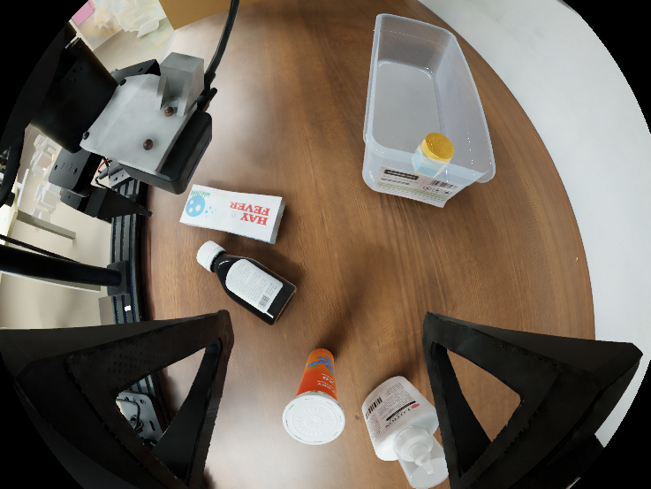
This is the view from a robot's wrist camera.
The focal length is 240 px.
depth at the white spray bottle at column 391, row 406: 17.0cm
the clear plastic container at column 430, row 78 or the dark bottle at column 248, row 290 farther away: The clear plastic container
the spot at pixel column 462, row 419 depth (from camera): 5.4cm
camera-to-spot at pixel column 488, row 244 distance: 26.2cm
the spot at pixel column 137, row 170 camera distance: 8.6cm
